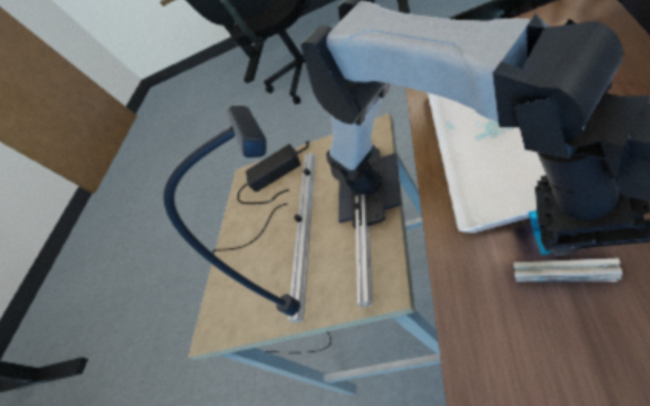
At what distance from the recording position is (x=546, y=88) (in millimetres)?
211

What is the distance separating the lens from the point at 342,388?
3.868 feet

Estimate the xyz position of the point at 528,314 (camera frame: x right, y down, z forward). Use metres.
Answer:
(0.260, 0.141, 0.423)

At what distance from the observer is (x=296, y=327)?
70.3 cm

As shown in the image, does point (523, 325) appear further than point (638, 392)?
Yes

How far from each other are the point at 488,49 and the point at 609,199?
185 mm

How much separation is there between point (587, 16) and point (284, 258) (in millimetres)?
792

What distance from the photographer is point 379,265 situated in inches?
26.63

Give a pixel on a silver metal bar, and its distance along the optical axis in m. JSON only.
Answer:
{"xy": [581, 268], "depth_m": 0.400}

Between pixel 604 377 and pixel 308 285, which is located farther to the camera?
pixel 308 285

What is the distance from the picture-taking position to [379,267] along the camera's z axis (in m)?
0.675

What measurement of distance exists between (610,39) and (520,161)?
13.92 inches

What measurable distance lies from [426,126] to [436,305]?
1.178 feet

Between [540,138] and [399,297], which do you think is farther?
[399,297]

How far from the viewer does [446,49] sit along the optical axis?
10.64 inches

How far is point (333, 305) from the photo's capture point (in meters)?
0.684

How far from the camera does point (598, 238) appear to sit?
32.2 cm

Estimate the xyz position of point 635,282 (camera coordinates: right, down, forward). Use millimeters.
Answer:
(372, 95, 374)
